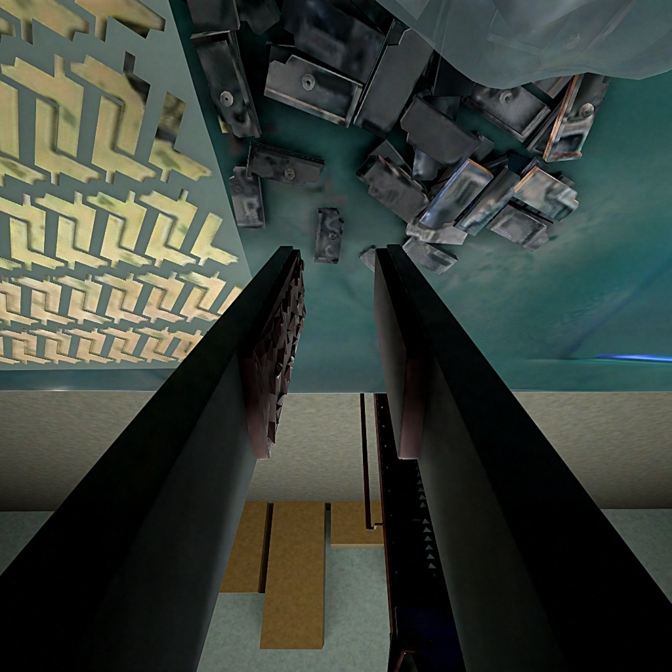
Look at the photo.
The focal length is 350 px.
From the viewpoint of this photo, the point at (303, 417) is 2006 millimeters away.
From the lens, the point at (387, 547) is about 577 millimeters away.
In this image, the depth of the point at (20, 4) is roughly 74 millimeters.
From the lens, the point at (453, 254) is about 129 millimeters away.
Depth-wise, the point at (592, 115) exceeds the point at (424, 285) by 25 millimeters.
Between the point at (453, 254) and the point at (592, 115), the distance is 53 millimeters.
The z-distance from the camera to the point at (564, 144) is 94 millimeters.
